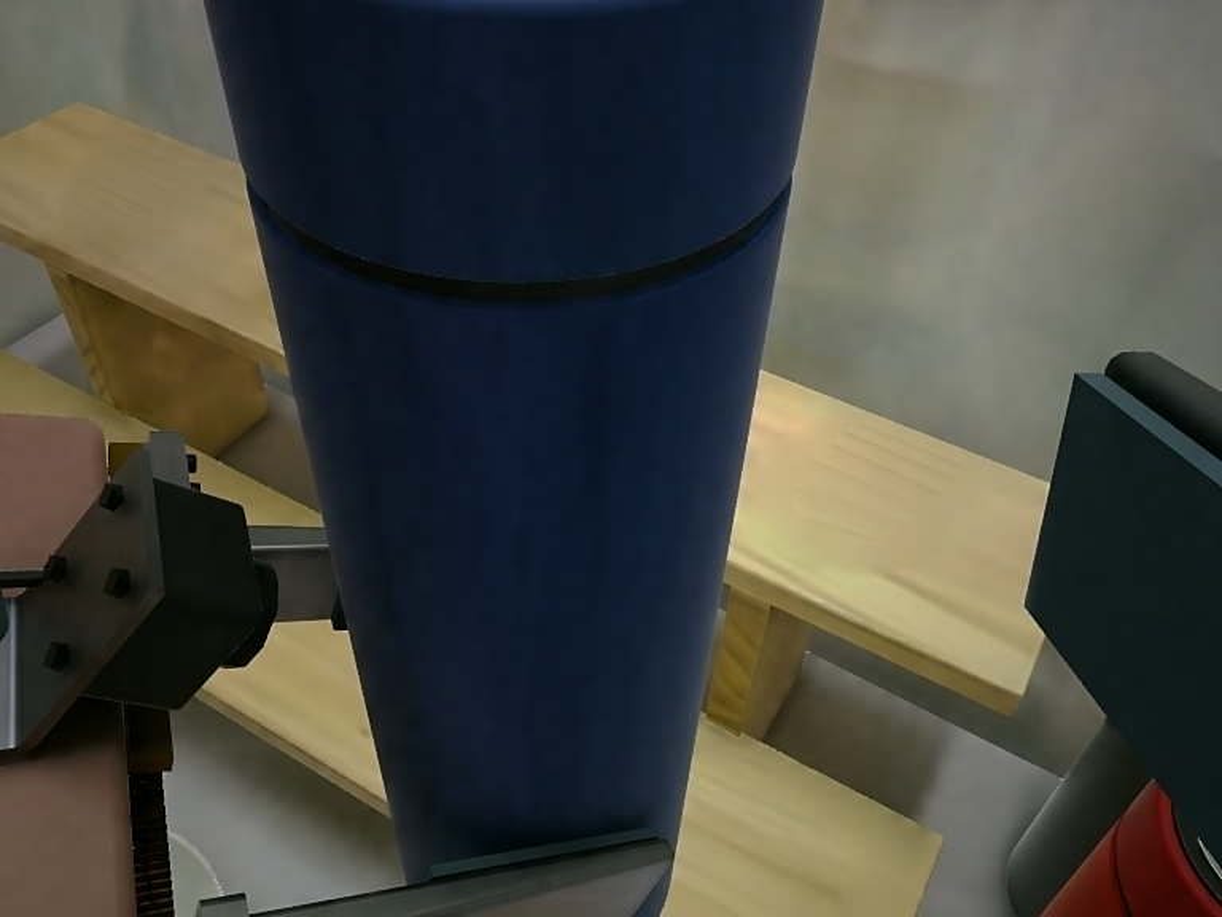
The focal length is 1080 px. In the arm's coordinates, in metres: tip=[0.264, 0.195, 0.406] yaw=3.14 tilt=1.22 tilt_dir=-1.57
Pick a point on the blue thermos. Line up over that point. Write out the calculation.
Blue thermos: at (463, 577)
Spot straight below the gripper: below the picture
Error right in the picture ~ -0.008 m
Error up in the picture ~ 0.031 m
Picture right, in the arm's axes = (cos(yaw), sin(yaw)) = (cos(3.14), sin(3.14)) = (-1.000, 0.002)
Picture up, in the arm's axes = (-sin(yaw), cos(yaw)) = (-0.002, -1.000)
Move = error right * picture right + error up * picture up = -0.008 * (-1.000, 0.002) + 0.031 * (-0.002, -1.000) = (0.008, -0.031) m
Target = tip + move = (0.264, 0.195) + (0.008, -0.031) = (0.272, 0.164) m
Distance to move = sqrt(0.008**2 + (-0.031)**2) = 0.032 m
Lined up already (within 0.02 m)? 0.032 >= 0.02, so no
